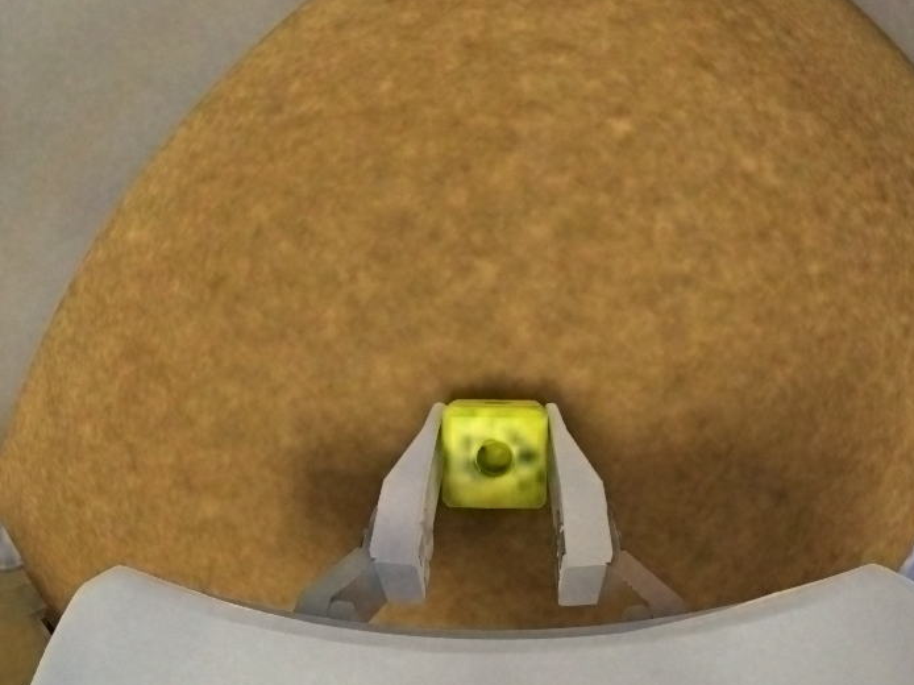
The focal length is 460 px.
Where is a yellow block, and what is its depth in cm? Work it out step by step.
Location: (514, 448)
Edge pixels: (442, 453), (547, 453)
Span in the image = 547 - 442 = 105 px
True span ~ 3.4 cm
Depth = focal length * true span / span in the image = 460 * 3.4 / 105 = 14.9 cm
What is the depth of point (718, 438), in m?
0.178
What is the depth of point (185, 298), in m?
0.183
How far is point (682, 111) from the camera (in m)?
0.193
